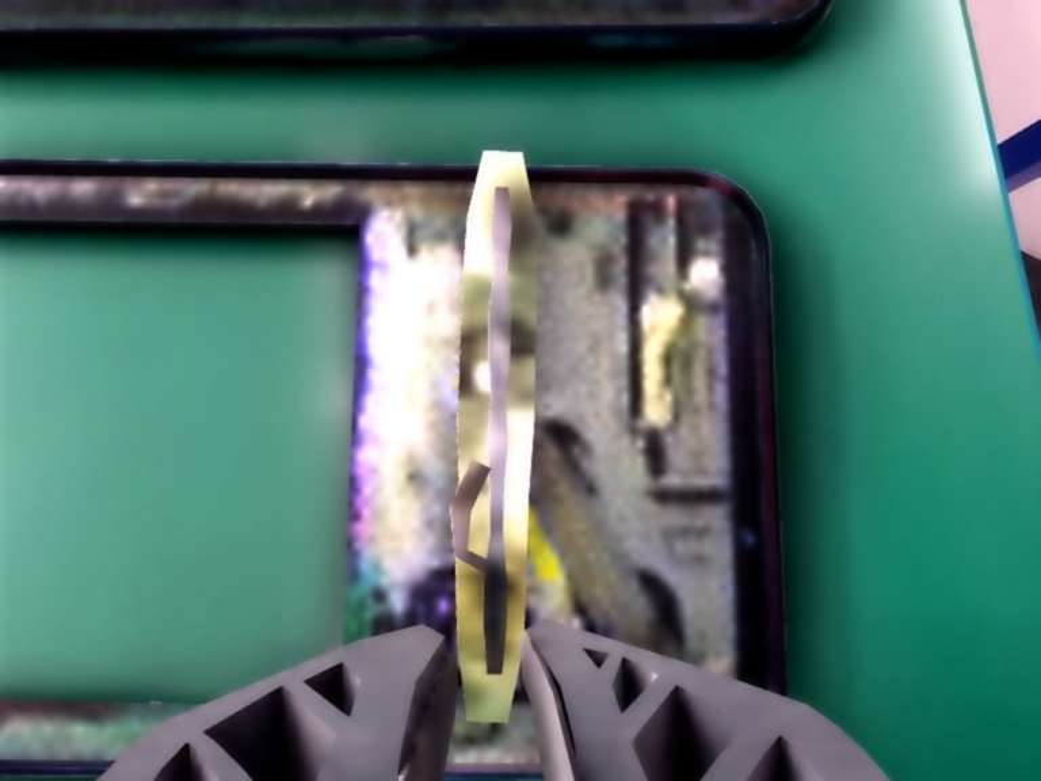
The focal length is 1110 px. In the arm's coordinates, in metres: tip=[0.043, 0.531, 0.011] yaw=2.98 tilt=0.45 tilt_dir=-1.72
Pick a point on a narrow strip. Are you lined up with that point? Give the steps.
Narrow strip: at (495, 430)
Going straight down, the gripper lands at: (490, 658)
Gap right in the picture ≈ 0.001 m
Gap up in the picture ≈ 0.025 m
Picture right, in the arm's axes = (cos(yaw), sin(yaw)) = (cos(2.98), sin(2.98)) = (-0.987, 0.161)
Picture up, in the arm's axes = (-sin(yaw), cos(yaw)) = (-0.161, -0.987)
Move = gap right × picture right + gap up × picture up = 0.001 × (-0.987, 0.161) + 0.025 × (-0.161, -0.987) = (-0.005, -0.025) m
Goal = tip + move = (0.043, 0.531) + (-0.005, -0.025) = (0.038, 0.506) m
Length of the move = √((-0.005)² + (-0.025)²) = 0.025 m
Lined up (within 0.02 m)? 0.025 ≥ 0.02, so no
